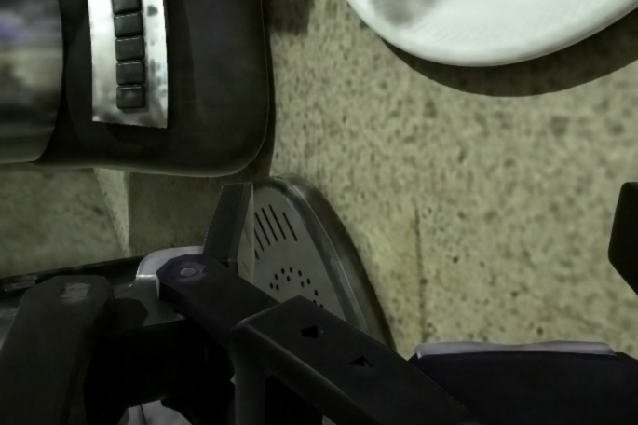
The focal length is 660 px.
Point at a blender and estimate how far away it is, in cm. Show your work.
Position in the image: (174, 53)
Opposite edges: (63, 34), (265, 45)
Span in the image = sqrt((265 - 63)^2 + (45 - 34)^2) = 202 px
Real span ≈ 11.7 cm
Distance from the camera = focal length * real span / span in the image = 660 * 11.7 / 202 = 38.2 cm
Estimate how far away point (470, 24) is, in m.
0.274
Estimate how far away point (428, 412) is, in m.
0.078
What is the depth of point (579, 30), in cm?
23.6
